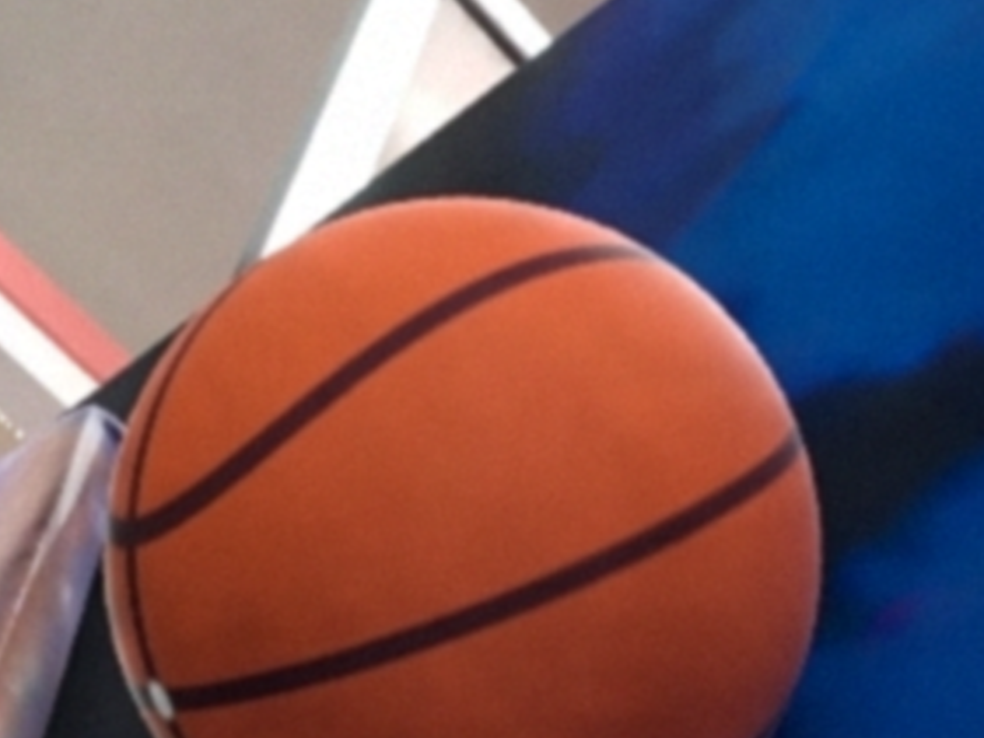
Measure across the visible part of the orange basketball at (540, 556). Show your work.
Actual span ≈ 5.6 cm
Edge pixels: (105, 556), (818, 556)
Span in pixels = 818 − 105 = 713 px
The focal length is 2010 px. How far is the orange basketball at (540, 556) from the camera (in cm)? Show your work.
Depth = focal length × actual span ÷ span in pixels = 2010 × 5.6 ÷ 713 = 15.8 cm
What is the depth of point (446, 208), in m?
0.164
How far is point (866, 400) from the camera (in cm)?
20.5
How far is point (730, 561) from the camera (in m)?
0.151
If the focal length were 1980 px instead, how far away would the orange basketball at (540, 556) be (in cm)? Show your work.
Depth = focal length × actual span ÷ span in pixels = 1980 × 5.6 ÷ 713 = 15.6 cm
